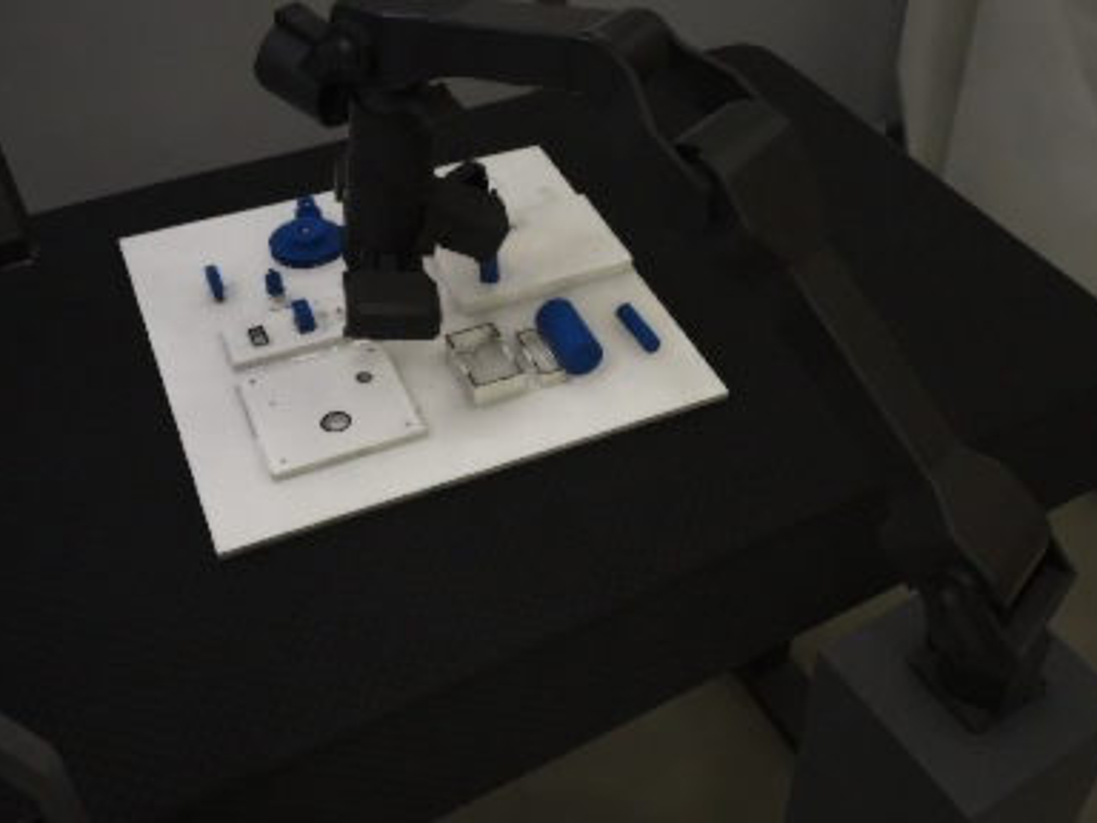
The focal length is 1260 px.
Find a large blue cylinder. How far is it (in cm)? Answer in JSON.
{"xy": [587, 352], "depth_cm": 96.1}
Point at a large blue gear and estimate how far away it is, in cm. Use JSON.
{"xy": [289, 235], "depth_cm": 105.4}
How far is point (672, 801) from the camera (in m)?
1.54
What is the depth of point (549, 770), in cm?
156.4
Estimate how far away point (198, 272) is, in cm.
104.6
